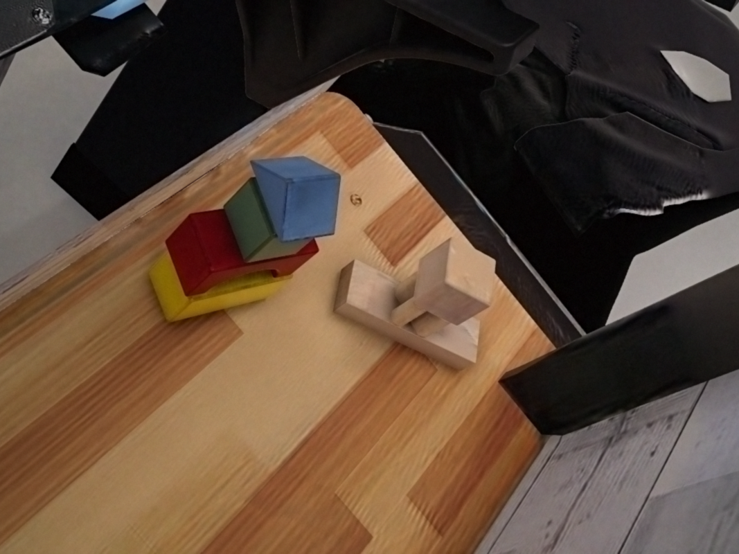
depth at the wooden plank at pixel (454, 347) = 54.3cm
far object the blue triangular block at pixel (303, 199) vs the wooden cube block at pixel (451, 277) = the wooden cube block
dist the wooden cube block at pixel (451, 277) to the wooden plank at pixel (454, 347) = 7.1cm
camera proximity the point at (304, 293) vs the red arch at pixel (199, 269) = the red arch at pixel (199, 269)
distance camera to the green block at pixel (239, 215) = 42.7cm
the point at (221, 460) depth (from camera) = 45.4cm
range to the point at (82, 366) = 43.5cm
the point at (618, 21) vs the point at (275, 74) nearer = the point at (275, 74)
